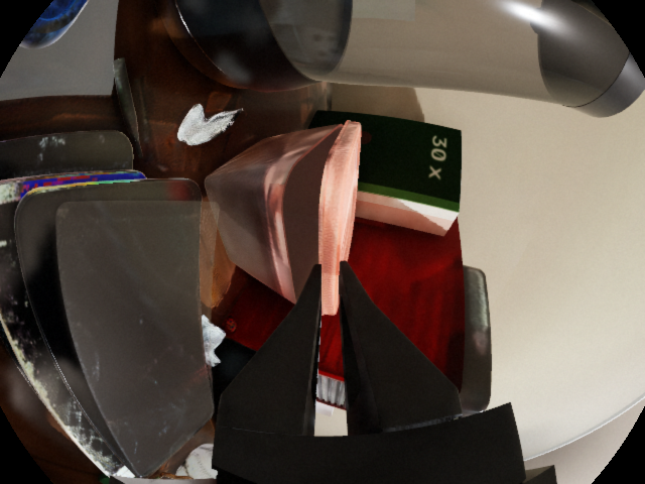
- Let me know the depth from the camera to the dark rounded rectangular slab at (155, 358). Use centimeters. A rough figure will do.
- The camera is 8 cm from the dark rounded rectangular slab at (155, 358).
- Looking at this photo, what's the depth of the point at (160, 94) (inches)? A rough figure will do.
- The point at (160, 94) sits about 3 in away.
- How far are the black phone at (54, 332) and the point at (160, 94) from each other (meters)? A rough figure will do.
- Roughly 0.11 m in a straight line.
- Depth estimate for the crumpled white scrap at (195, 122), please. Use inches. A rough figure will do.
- That's 4 in.
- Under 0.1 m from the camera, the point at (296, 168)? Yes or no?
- No.
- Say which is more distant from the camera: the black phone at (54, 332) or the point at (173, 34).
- The point at (173, 34) sits farther back.
